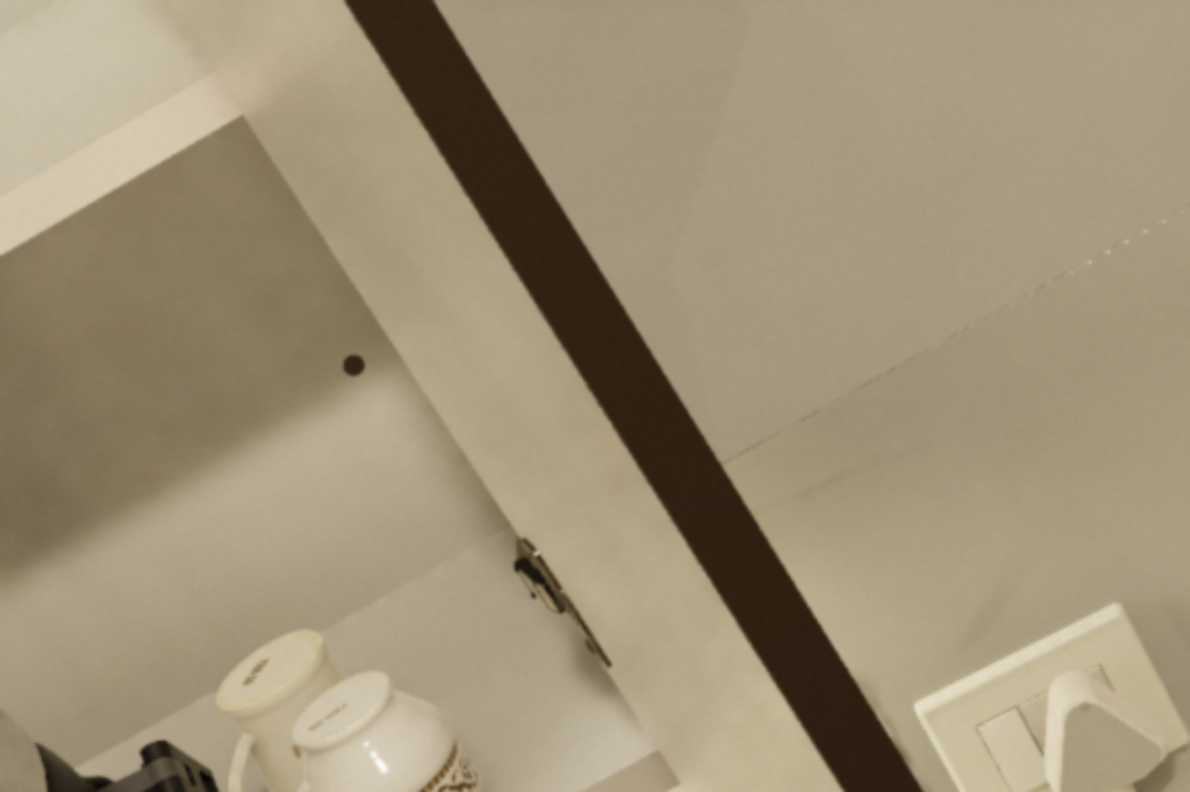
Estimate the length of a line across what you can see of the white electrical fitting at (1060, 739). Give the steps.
Real size ≈ 11.6 cm
Opposite edges: (959, 790), (1165, 688)
Size in pixels = sqrt((1165 - 959)^2 + (790 - 688)^2) = 230 px
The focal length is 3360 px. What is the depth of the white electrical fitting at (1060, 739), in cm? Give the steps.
Depth = focal length * real size / size in pixels = 3360 * 11.6 / 230 = 169.5 cm
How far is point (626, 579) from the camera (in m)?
1.05
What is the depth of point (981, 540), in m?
1.66
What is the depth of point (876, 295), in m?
1.60
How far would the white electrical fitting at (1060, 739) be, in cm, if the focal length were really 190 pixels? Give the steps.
Depth = focal length * real size / size in pixels = 190 * 11.6 / 230 = 9.6 cm
